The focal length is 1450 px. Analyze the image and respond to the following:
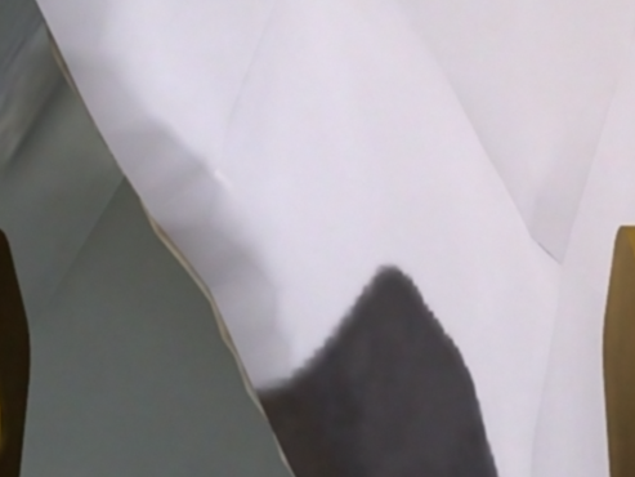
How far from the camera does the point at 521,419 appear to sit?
122 mm

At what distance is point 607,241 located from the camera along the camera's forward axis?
0.459 feet

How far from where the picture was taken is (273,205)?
0.307 feet

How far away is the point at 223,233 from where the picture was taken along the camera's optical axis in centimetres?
9.0

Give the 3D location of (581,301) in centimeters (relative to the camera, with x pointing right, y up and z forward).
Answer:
(2.5, -0.6, 13.5)

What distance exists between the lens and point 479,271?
0.121 meters

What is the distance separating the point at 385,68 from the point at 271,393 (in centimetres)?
3.0

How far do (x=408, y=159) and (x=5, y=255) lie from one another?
3.1 centimetres

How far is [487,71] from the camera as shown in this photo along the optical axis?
0.413 ft

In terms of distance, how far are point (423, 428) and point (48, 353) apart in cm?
13.6

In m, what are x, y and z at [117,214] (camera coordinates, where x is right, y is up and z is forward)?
(-0.032, 0.004, 0.237)

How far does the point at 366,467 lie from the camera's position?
0.101 meters

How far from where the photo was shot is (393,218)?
0.110 m

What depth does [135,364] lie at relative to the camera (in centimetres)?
23.5

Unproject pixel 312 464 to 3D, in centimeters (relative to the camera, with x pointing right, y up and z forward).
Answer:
(0.0, -1.5, 9.8)
